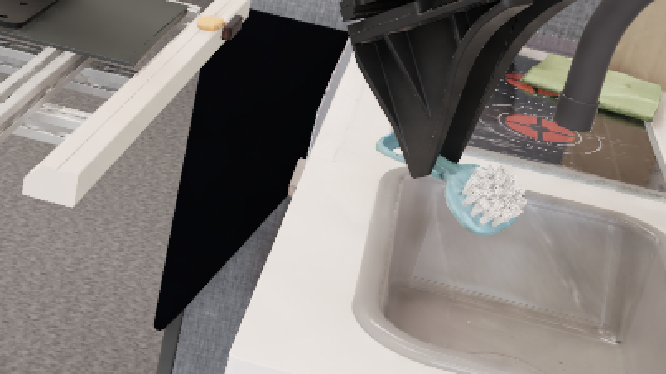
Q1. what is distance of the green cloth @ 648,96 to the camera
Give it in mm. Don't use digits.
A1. one thousand forty-seven millimetres

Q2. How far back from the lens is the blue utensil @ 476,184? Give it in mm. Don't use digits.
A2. six hundred thirty-five millimetres

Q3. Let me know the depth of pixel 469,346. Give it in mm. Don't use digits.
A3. seven hundred thirty-nine millimetres

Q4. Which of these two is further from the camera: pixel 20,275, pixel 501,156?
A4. pixel 20,275

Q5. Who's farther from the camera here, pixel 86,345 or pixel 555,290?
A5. pixel 86,345

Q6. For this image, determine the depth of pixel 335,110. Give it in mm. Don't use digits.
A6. eight hundred seventy-nine millimetres

